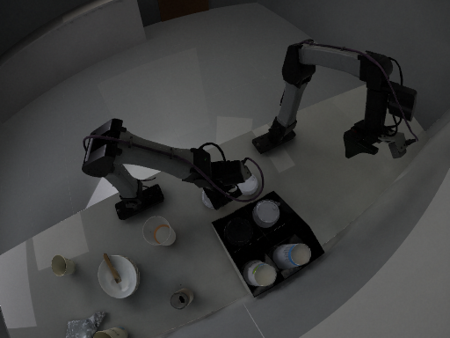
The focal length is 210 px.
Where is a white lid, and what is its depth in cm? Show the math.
Pixel: (264, 210)
Edges: (265, 226), (267, 200)
Apparent size = √((267 − 265)² + (226 − 200)²) = 26 px
Actual size ≈ 9.0 cm
Depth = focal length × actual size ÷ apparent size = 210 × 9.0 ÷ 26 = 72.7 cm
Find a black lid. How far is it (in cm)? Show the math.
Pixel: (235, 231)
Edges: (228, 241), (248, 221)
Apparent size = √((248 − 228)² + (241 − 221)²) = 28 px
Actual size ≈ 8.9 cm
Depth = focal length × actual size ÷ apparent size = 210 × 8.9 ÷ 28 = 66.8 cm
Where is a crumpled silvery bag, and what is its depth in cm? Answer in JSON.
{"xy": [91, 322], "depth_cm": 55.6}
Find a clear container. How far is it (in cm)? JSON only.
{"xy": [160, 226], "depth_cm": 70.6}
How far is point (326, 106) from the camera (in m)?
1.029
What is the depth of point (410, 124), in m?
1.022
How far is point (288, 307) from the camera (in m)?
0.333
